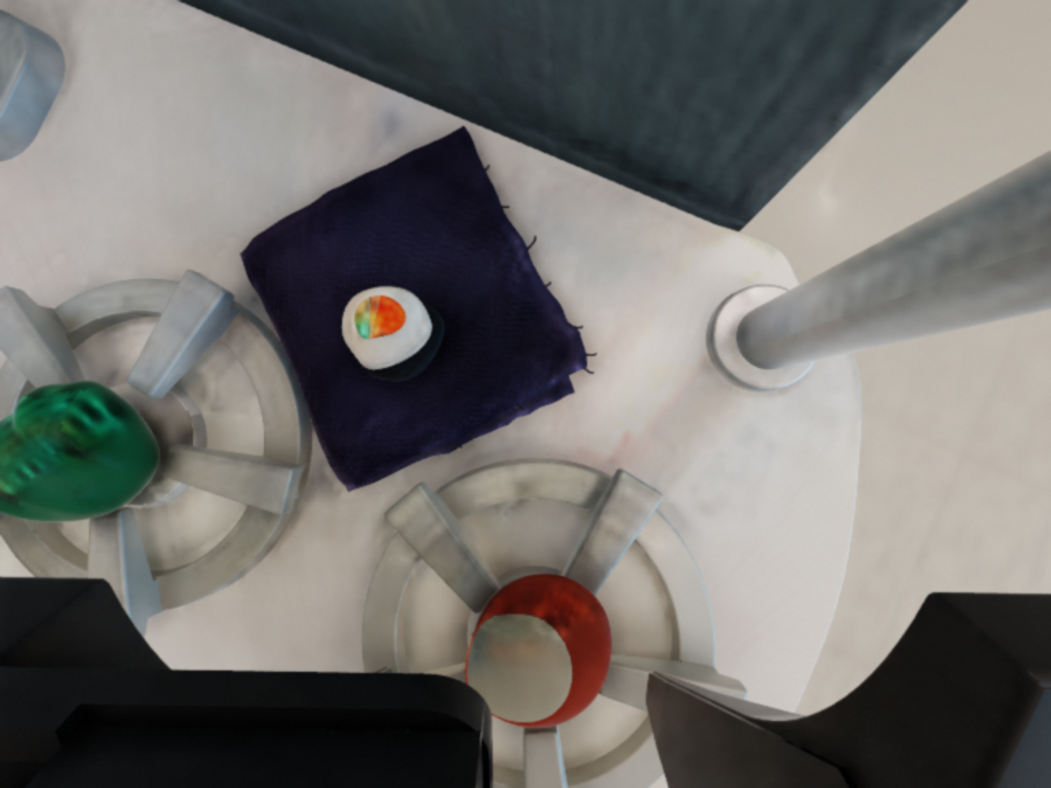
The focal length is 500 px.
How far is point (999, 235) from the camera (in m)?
0.077
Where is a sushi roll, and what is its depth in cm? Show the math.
Position in the image: (397, 352)
Edges: (349, 303), (429, 361)
Size in pixels = sqrt((429 - 349)^2 + (361 - 303)^2) = 99 px
Actual size: about 3.4 cm
Depth = focal length * actual size / size in pixels = 500 * 3.4 / 99 = 17.2 cm
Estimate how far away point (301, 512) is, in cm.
19.7
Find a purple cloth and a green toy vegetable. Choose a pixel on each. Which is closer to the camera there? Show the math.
Purple cloth: pixel (464, 231), depth: about 19.4 cm
Green toy vegetable: pixel (86, 460), depth: about 15.4 cm
Compare the depths: 15.4 < 19.4
Closer: green toy vegetable
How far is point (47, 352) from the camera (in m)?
0.180
